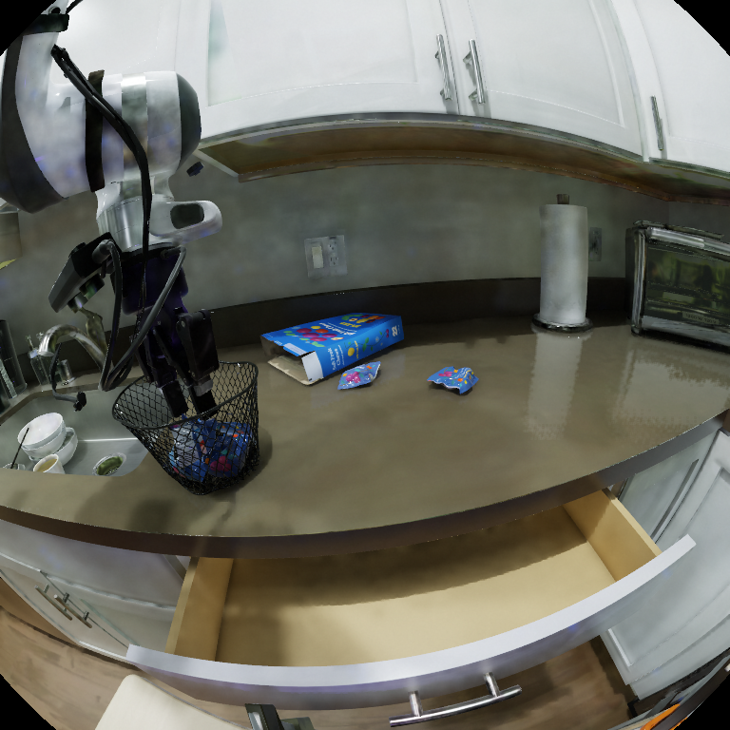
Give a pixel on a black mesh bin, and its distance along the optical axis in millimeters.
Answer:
(169, 472), 327 millimeters

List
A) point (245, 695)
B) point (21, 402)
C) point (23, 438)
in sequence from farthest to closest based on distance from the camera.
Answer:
point (21, 402)
point (23, 438)
point (245, 695)

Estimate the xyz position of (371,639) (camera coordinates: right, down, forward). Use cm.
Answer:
(0.7, 32.5, 29.6)

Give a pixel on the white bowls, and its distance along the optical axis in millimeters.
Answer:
(50, 426), 645 millimeters

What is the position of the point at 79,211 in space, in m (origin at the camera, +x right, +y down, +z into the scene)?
(-0.837, -0.450, 0.632)

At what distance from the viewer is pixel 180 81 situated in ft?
0.508

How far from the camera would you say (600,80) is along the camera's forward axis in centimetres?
36.9

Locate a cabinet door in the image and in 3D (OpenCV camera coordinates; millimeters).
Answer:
(99,606), at (-541, 492, 381)

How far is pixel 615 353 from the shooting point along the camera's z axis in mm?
573

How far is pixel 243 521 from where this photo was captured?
29.1cm

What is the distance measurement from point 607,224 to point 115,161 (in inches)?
47.51

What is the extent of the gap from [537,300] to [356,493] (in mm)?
814

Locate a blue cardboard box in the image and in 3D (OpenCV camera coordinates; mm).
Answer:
(343,347), at (-39, -32, 599)

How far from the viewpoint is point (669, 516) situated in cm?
42.4

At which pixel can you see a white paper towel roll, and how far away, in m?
(566, 253), 0.648 m

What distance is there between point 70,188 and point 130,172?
51 millimetres

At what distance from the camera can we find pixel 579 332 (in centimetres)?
69.4

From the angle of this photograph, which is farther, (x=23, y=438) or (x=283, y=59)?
(x=23, y=438)

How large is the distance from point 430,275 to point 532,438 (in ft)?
1.850

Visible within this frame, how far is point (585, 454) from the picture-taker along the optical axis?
1.058ft

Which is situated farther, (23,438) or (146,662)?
(23,438)

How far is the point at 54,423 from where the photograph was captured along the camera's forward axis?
0.652 metres
